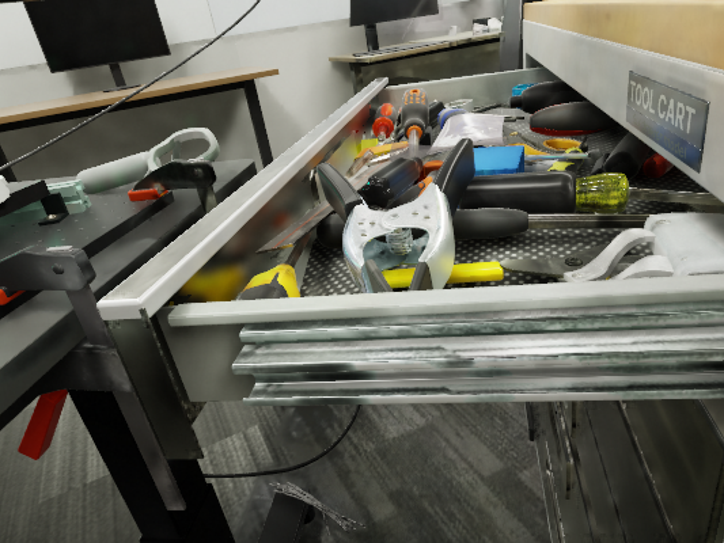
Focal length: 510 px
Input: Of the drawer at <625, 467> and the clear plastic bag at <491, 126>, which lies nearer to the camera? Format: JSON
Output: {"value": "drawer"}
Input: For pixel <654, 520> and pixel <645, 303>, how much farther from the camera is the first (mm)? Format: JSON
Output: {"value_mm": 82}
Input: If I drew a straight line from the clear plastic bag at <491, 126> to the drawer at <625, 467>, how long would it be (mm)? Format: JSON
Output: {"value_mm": 305}
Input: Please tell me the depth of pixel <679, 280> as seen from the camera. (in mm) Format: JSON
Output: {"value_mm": 159}
